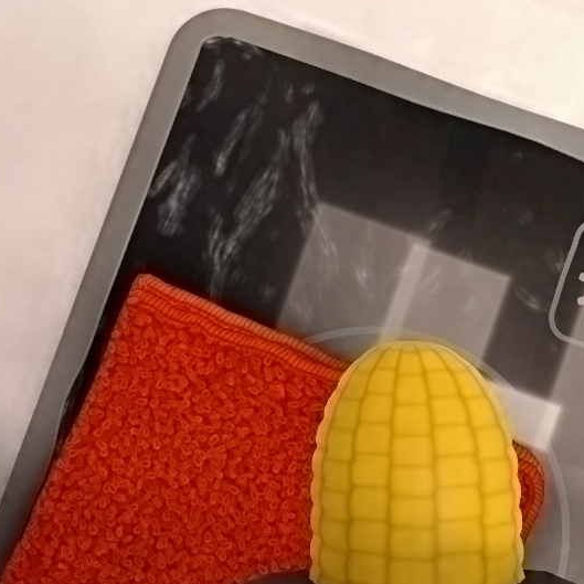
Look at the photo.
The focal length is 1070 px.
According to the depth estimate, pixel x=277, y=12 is twenty-six centimetres from the camera.
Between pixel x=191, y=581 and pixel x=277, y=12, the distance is thirteen centimetres.
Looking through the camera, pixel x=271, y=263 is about twenty-five centimetres away.
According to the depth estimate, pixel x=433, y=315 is twenty-five centimetres from the camera.
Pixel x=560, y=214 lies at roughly twenty-four centimetres from the camera.
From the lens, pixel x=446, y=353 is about sixteen centimetres away.
